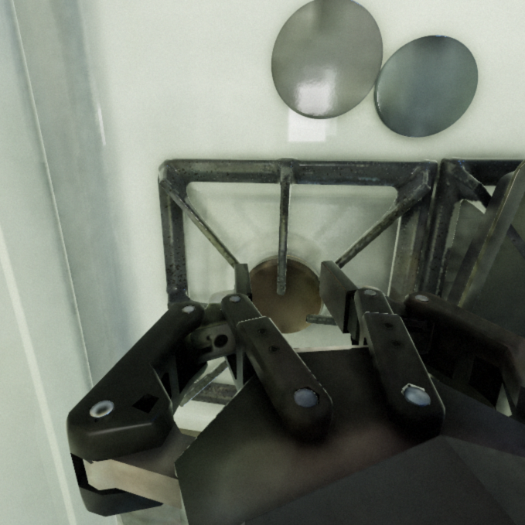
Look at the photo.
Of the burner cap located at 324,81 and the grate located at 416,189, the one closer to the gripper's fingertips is the grate.
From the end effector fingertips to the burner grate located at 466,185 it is 151 millimeters.
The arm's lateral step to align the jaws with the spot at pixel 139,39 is 100 millimeters to the left.
